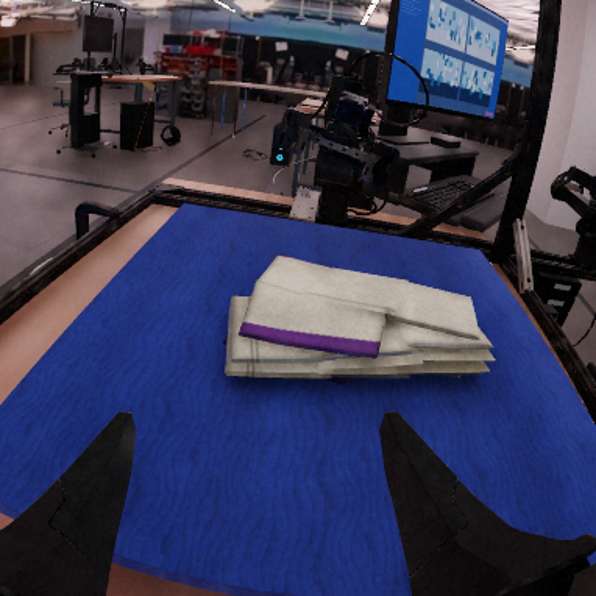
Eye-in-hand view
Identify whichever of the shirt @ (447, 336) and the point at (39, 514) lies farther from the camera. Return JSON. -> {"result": "shirt @ (447, 336)"}
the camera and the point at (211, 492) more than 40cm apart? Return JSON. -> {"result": false}
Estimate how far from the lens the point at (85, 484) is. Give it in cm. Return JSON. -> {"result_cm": 8.9}
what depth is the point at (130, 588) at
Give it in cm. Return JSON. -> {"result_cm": 21.0}
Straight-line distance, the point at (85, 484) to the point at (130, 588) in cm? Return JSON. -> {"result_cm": 20.1}
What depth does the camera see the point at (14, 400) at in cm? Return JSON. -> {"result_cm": 22.4}
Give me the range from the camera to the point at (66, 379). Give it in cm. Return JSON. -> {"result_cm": 25.3}
